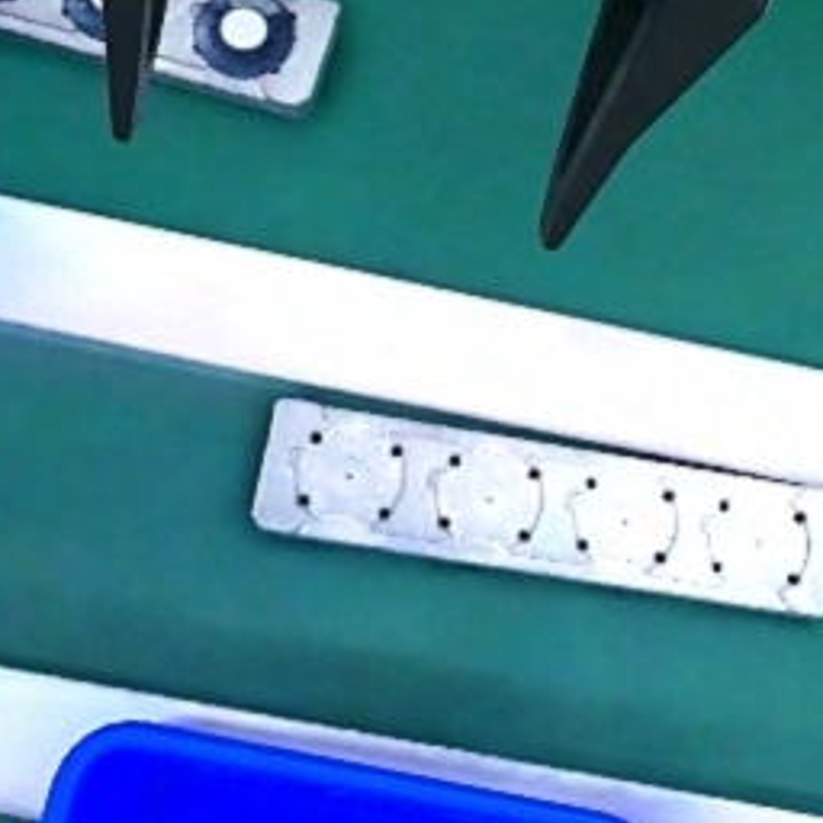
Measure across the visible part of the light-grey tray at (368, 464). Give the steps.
Real span: about 4.7 cm
Edges: (540, 575), (561, 447)
Apparent span = sqrt((561 - 540)^2 + (575 - 447)^2) = 130 px
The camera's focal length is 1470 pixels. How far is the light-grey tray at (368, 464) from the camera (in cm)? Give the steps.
Distance from the camera = focal length * real span / apparent span = 1470 * 4.7 / 130 = 53.1 cm
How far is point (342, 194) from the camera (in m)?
0.563
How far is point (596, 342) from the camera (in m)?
0.560
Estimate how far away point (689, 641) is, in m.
0.537
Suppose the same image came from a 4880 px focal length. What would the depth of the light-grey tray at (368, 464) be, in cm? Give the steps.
Distance from the camera = focal length * real span / apparent span = 4880 * 4.7 / 130 = 176.4 cm
